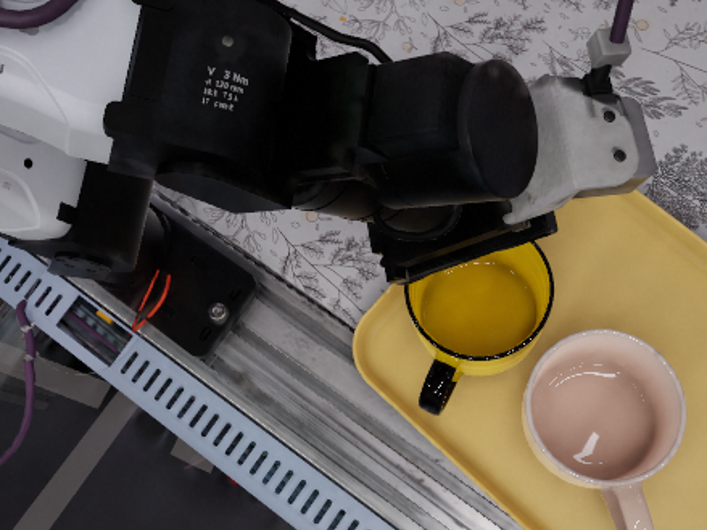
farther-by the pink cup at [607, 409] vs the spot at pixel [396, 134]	0.26 meters.
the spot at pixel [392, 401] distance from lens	0.64 meters.
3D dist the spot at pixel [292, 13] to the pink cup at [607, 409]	0.36 meters.
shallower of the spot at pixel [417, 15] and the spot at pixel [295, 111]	The spot at pixel [295, 111].
